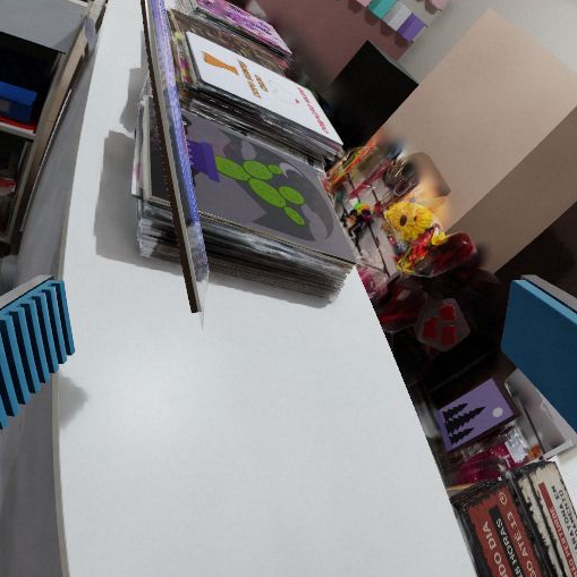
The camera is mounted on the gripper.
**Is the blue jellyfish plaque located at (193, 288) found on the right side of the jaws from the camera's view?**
no

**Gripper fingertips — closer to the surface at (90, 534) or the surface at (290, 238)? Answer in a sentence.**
Checking the surface at (90, 534) against the surface at (290, 238), the one nearer my gripper is the surface at (90, 534).

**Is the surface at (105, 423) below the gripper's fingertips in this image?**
Yes.

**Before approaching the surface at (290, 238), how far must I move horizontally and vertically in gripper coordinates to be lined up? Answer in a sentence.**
In the gripper's own frame, pointing the fingers straight at the surface at (290, 238) calls for a shift of 4 mm to the right and 75 mm down.

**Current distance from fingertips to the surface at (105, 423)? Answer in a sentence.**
The distance from the fingertips to the surface at (105, 423) is 296 mm.

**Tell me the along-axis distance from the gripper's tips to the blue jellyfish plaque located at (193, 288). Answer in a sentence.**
The axial distance from the jaws to the blue jellyfish plaque located at (193, 288) is 43 mm.

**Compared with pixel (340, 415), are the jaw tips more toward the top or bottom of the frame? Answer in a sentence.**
The jaw tips are nearer the top of the frame than pixel (340, 415).

